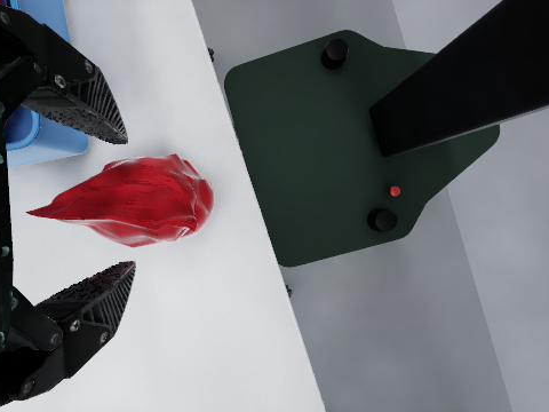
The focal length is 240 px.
Where along the depth axis is the spot at [326, 263], counting from the camera? A rough figure will do.

106 cm

Where along the depth axis is the red bag located at [156, 211], counting from the camera? A rough figure will do.

15 cm

Where along the depth axis is the spot at [187, 277], counting from the camera? A rough figure will do.

24 cm

Where along the depth axis is the spot at [442, 263], counting from the camera? A rough figure will do.

110 cm

